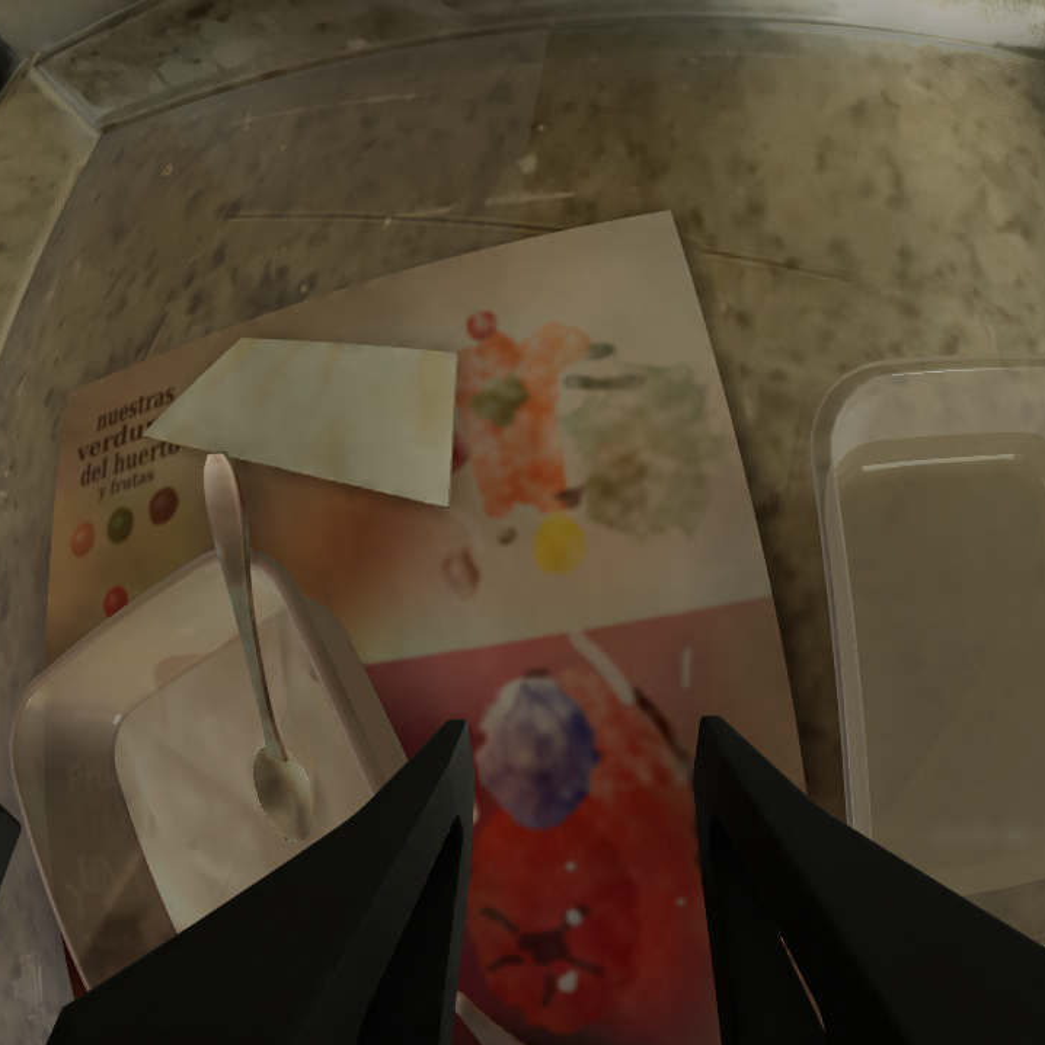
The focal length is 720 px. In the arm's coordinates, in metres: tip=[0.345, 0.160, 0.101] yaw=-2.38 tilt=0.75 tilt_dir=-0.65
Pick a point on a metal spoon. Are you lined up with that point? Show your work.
Metal spoon: pixel (221, 481)
Spot straight below the gripper: (631, 739)
Offset right in the picture ~ -0.101 m
Offset up in the picture ~ 0.066 m
Picture right, in the arm's axes = (cos(yaw), sin(yaw)) = (cos(-2.38), sin(-2.38)) = (-0.724, -0.690)
Picture up, in the arm's axes = (-sin(yaw), cos(yaw)) = (0.690, -0.724)
Move = offset right * picture right + offset up * picture up = -0.101 * (-0.724, -0.690) + 0.066 * (0.690, -0.724) = (0.119, 0.022) m
New position = tip + move = (0.345, 0.160) + (0.119, 0.022) = (0.464, 0.182) m
Length of the move = sqrt(0.119**2 + 0.022**2) = 0.121 m
Lined up (within 0.02 m)? 0.121 >= 0.02, so no
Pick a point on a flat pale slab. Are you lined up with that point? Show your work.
Flat pale slab: pixel (300, 419)
Spot straight below the gripper: (631, 739)
Offset right in the picture ~ -0.117 m
Offset up in the picture ~ 0.115 m
Picture right, in the arm's axes = (cos(yaw), sin(yaw)) = (cos(-2.38), sin(-2.38)) = (-0.724, -0.690)
Picture up, in the arm's axes = (-sin(yaw), cos(yaw)) = (0.690, -0.724)
Move = offset right * picture right + offset up * picture up = -0.117 * (-0.724, -0.690) + 0.115 * (0.690, -0.724) = (0.164, -0.003) m
New position = tip + move = (0.345, 0.160) + (0.164, -0.003) = (0.509, 0.157) m
Length of the move = sqrt(0.164**2 + (-0.003)**2) = 0.164 m
Lined up (within 0.02 m)? 0.164 >= 0.02, so no
